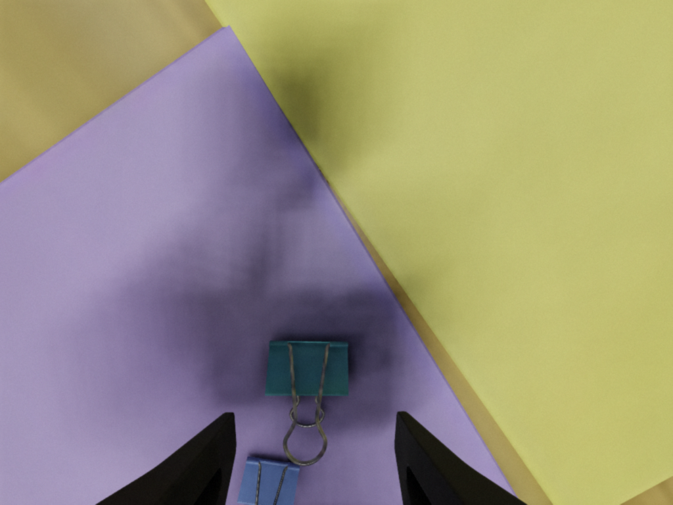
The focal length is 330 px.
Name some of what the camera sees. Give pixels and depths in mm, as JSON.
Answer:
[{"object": "teal binder clip", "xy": [309, 369], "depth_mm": 134}]

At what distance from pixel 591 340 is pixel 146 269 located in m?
0.192

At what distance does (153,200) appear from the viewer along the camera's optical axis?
0.124m

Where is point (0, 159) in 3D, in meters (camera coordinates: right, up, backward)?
(-0.120, 0.033, -0.120)

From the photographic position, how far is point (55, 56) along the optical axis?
11.3cm

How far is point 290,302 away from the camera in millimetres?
137

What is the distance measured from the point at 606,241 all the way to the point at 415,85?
0.332 feet

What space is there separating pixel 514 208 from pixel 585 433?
0.120 metres

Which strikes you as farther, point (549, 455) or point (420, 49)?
point (549, 455)

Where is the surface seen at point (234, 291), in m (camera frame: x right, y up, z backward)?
(-0.041, -0.016, -0.135)

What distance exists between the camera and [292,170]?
12.4cm

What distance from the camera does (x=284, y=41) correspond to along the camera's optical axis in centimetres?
11.3

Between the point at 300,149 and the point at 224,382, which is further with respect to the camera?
the point at 224,382

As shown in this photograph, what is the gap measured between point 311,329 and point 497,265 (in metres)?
0.081

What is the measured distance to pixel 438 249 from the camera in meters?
0.135

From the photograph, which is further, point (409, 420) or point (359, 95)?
point (359, 95)

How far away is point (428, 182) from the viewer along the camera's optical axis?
0.420 feet

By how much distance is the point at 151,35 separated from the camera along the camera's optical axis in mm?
113
